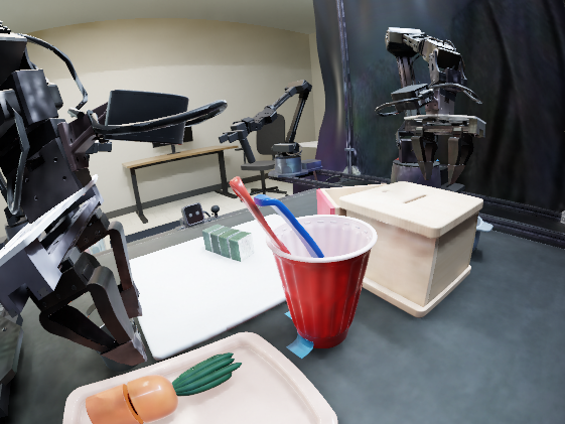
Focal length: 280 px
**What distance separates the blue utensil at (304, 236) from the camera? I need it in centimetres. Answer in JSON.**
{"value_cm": 19.9}

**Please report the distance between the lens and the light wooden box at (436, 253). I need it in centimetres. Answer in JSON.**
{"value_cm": 25.3}

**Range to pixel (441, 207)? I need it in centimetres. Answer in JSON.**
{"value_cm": 28.5}

